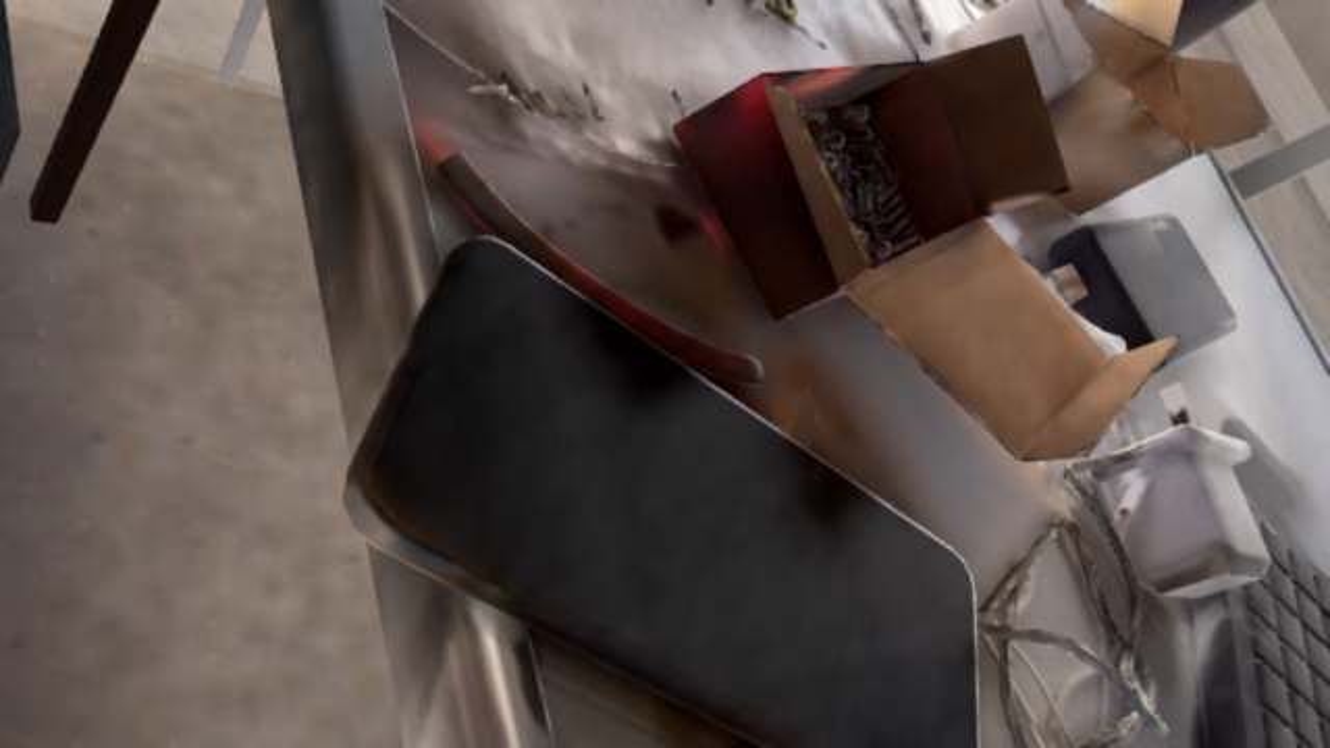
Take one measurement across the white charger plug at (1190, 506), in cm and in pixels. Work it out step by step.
Physical size ~ 6.5 cm
Endpoints: (1150, 421), (1228, 587)
Size in pixels = sqrt((1228 - 1150)**2 + (587 - 421)**2) = 183 px
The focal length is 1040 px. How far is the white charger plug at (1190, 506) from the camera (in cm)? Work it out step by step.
Distance from the camera = focal length * physical size / size in pixels = 1040 * 6.5 / 183 = 36.9 cm
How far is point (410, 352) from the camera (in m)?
0.19
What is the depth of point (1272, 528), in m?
0.42
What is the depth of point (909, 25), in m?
0.44
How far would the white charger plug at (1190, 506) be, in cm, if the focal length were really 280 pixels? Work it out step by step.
Distance from the camera = focal length * physical size / size in pixels = 280 * 6.5 / 183 = 9.9 cm
